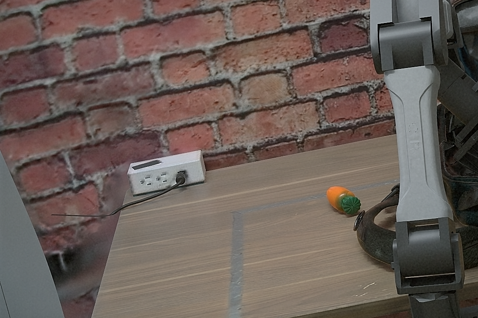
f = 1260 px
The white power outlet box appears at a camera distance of 2.4 m.
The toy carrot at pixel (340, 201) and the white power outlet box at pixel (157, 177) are 0.4 m apart.
